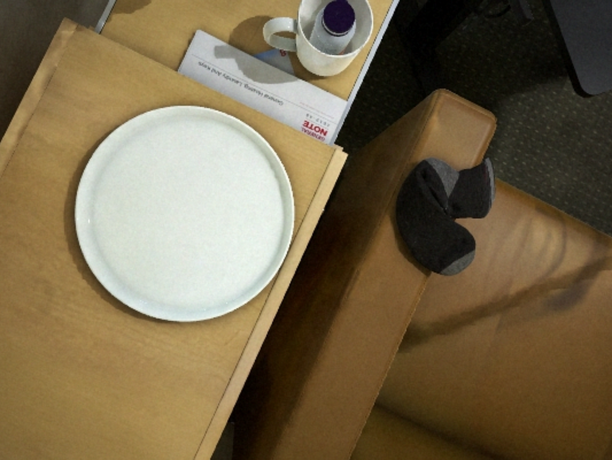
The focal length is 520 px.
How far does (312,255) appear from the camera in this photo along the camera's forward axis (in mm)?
1179

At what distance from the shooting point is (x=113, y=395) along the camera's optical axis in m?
0.640

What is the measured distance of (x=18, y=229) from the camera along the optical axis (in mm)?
633

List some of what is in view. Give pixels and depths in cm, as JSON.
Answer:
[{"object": "white plate", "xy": [187, 255], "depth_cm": 64.8}, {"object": "dark grey socks", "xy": [420, 211], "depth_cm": 68.8}]

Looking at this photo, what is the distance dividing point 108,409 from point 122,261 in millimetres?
183

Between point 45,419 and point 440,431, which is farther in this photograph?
point 440,431

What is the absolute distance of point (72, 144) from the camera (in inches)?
25.29

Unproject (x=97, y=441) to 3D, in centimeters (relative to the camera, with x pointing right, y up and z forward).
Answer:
(-25.5, -25.7, 63.7)

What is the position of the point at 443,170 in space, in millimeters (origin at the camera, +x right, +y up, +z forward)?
(186, 80, 699)

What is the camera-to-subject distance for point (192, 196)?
2.134ft

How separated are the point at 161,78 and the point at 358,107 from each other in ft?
2.811

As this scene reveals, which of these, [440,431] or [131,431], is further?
[440,431]

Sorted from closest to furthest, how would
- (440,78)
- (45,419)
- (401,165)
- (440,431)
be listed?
(45,419)
(401,165)
(440,431)
(440,78)

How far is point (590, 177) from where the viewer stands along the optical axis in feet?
4.962

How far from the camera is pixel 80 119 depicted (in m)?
0.644

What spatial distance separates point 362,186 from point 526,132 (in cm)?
77.7

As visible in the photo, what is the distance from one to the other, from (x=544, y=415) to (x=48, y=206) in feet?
3.093

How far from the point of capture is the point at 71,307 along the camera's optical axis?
63.7 centimetres
